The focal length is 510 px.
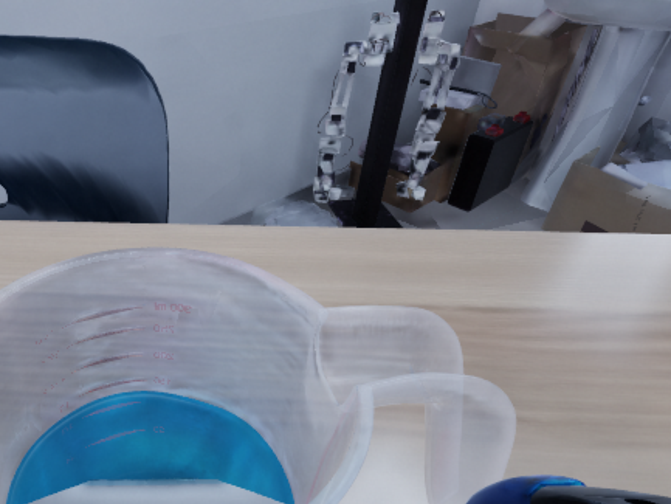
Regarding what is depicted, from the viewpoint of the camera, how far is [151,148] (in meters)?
0.400

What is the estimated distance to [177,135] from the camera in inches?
49.05

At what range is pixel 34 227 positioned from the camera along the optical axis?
27.7cm

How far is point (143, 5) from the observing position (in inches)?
39.40

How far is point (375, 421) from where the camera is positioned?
0.723 feet

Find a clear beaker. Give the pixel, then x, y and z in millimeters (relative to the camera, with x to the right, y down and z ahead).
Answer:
(55,390), at (-87, 42, 137)

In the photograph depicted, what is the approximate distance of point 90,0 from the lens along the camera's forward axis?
0.895 metres
